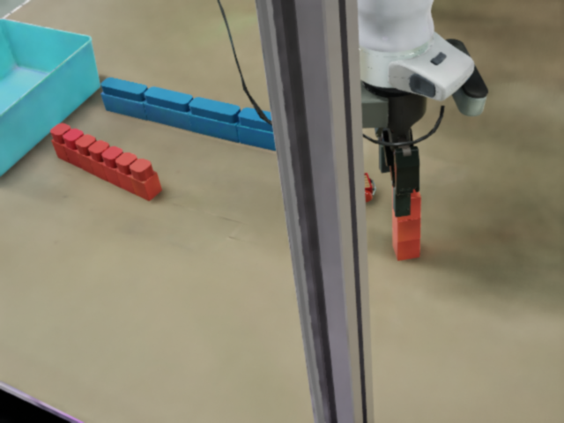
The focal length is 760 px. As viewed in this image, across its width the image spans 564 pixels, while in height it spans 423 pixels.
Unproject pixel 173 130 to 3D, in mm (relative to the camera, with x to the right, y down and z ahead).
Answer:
(-193, -143, 1341)

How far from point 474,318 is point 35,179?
0.758m

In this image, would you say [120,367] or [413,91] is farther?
[120,367]

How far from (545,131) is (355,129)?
88.0 centimetres

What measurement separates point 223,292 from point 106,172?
327mm

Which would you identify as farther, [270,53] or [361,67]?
[361,67]

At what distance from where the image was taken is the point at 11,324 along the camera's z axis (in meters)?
1.056

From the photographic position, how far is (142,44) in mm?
1569

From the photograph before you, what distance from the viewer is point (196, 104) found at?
129.4 cm

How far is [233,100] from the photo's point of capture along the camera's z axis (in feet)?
4.552

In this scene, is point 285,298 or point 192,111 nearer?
point 285,298

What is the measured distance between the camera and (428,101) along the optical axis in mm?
1320

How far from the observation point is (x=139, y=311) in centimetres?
104.7

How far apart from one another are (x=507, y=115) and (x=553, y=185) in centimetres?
18.4

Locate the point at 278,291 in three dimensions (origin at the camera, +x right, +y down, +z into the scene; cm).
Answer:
(-0.4, 11.0, 104.6)

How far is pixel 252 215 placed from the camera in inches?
45.74

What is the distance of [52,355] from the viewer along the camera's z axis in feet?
3.310
